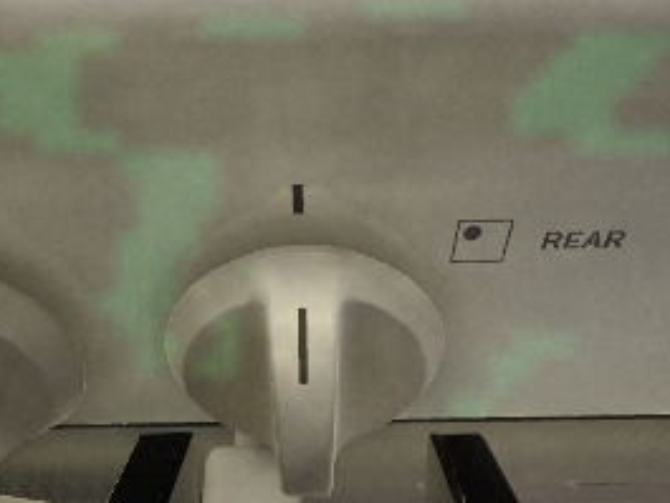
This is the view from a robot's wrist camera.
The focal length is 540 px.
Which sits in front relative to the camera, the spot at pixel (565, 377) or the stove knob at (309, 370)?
The closer one is the stove knob at (309, 370).
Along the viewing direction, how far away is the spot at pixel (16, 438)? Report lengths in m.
Roughly 0.115m from the viewpoint.
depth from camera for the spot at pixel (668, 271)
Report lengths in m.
0.108m or so.
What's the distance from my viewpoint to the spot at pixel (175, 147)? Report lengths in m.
Approximately 0.085m.
